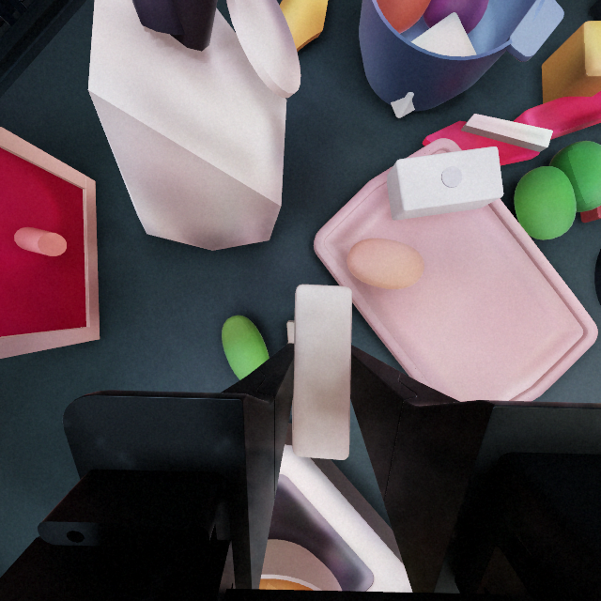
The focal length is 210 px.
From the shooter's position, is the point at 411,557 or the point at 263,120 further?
the point at 263,120

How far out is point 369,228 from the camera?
0.182 meters

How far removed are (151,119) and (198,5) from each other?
37 millimetres

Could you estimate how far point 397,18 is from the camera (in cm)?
16.7

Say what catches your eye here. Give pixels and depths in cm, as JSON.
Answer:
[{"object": "flat red slab", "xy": [523, 133], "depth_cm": 17.9}, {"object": "white tapered block", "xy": [147, 91], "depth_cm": 7.2}, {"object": "green ellipsoid", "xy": [555, 191], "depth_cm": 16.2}, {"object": "peach egg", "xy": [401, 272], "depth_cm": 15.2}]

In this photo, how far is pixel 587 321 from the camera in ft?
0.582

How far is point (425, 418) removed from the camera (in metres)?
0.047

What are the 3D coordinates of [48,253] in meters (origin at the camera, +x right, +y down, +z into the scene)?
(-0.167, -0.031, 0.140)

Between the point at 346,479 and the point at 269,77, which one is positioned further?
the point at 346,479

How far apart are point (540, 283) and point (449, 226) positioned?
0.302ft

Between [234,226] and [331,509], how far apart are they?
21.9cm

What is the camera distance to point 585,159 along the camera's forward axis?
16.4 centimetres

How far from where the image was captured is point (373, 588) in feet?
0.519

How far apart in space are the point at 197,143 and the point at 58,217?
166 mm

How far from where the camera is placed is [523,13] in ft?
0.493

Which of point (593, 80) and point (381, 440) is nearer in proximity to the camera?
point (381, 440)

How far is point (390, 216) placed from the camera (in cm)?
18.2

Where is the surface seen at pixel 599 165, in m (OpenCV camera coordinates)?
(0.230, -0.103, 0.162)
